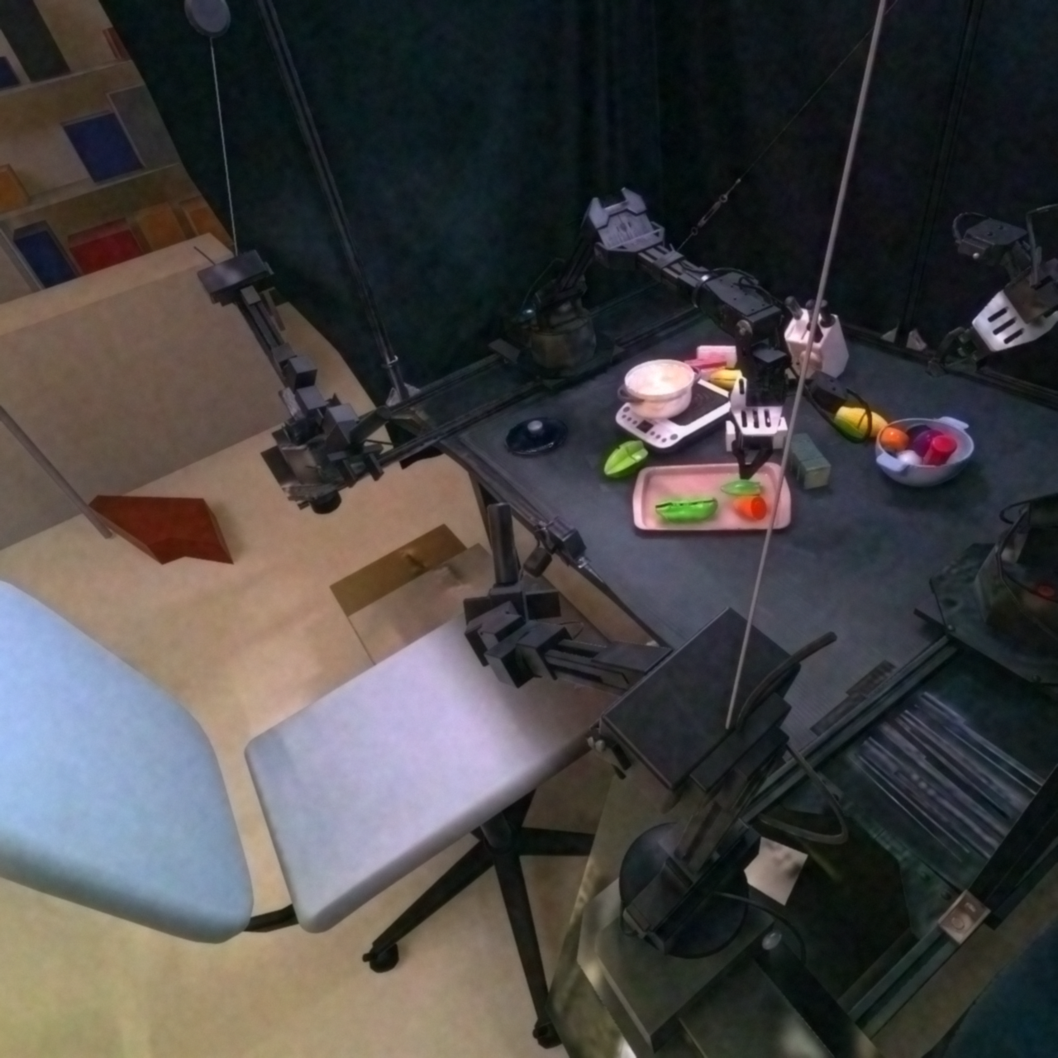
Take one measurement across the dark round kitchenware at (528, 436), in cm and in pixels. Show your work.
Real size ≈ 11.8 cm
Endpoints: (505, 436), (567, 436)
Size in the image = 567 - 505 = 62 px
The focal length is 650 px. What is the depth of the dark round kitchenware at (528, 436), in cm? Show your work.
Depth = focal length · real size / size in the image = 650 · 11.8 / 62 = 123.7 cm
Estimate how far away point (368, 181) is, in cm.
112.5
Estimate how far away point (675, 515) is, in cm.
95.6
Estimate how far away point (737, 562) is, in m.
0.892
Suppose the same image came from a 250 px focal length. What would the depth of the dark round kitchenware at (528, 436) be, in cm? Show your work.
Depth = focal length · real size / size in the image = 250 · 11.8 / 62 = 47.6 cm
